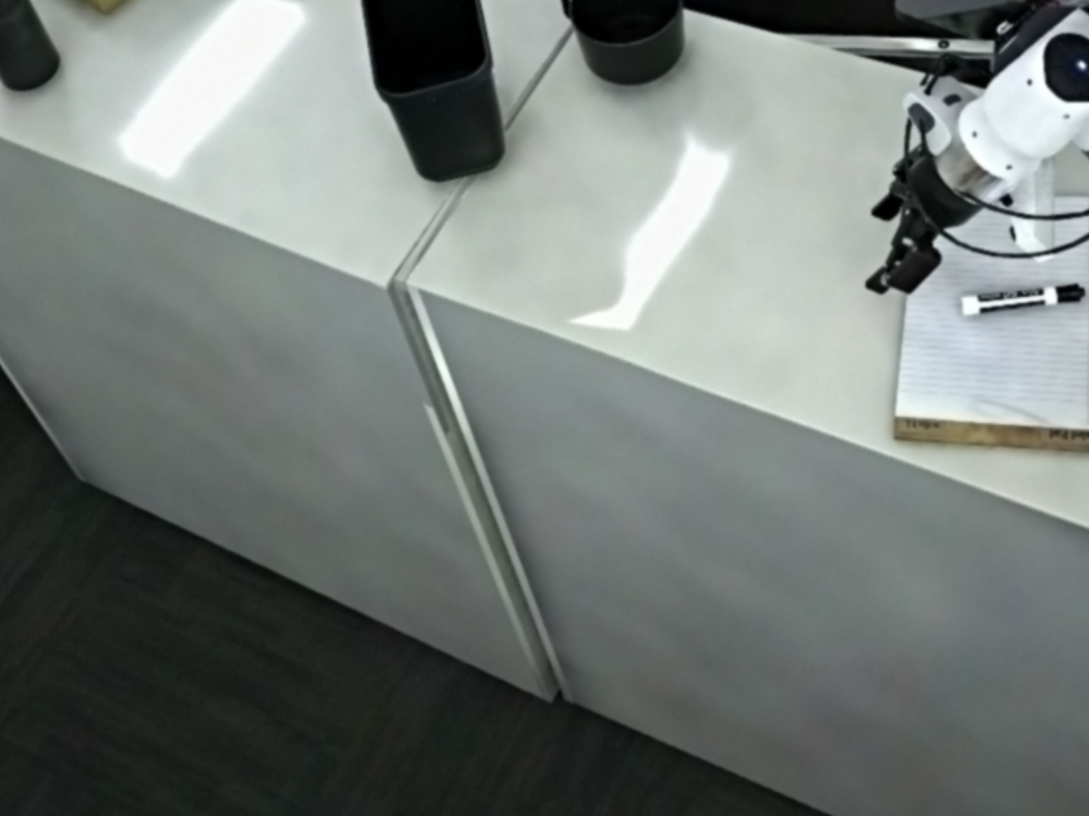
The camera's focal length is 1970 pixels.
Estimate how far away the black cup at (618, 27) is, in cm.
216.7
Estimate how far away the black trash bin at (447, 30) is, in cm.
206.7
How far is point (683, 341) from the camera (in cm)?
199.9
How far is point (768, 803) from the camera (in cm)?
274.9
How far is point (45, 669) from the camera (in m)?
3.04
